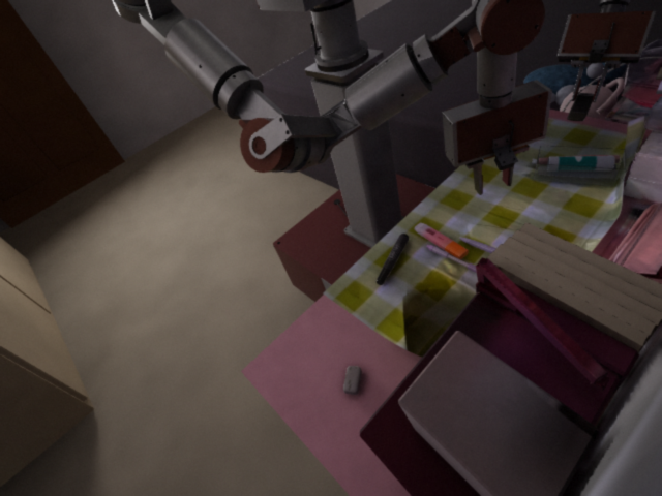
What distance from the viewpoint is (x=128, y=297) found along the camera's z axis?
1918mm

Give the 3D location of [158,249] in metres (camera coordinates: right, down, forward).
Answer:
(-0.970, 0.009, 2.133)

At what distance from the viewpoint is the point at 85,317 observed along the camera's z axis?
6.191ft

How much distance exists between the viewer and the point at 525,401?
0.874 feet

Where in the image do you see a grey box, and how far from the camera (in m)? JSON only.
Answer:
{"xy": [492, 439], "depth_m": 0.255}

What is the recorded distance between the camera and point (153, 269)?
2024mm

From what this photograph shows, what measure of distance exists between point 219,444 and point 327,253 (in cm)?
75.3

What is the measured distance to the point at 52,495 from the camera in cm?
130.9

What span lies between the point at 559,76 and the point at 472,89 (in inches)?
11.88

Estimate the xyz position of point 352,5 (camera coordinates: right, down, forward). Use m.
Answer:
(0.049, -0.555, 0.866)

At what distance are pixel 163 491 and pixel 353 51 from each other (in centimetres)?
144.0

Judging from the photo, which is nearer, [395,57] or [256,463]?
[395,57]

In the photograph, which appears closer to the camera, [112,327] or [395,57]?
[395,57]

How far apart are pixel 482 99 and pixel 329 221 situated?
0.940 meters

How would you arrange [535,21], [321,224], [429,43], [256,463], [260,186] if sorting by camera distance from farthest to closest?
1. [260,186]
2. [321,224]
3. [256,463]
4. [429,43]
5. [535,21]

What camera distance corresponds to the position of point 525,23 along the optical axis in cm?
42.0

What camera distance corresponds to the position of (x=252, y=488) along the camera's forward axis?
117.9cm

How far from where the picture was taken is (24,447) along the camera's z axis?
136.9 centimetres

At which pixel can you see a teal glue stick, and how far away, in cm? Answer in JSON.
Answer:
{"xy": [572, 161], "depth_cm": 77.1}

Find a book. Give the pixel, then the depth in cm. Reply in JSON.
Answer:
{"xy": [589, 282], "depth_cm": 39.5}

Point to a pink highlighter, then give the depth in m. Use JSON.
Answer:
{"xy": [435, 238], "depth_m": 0.755}
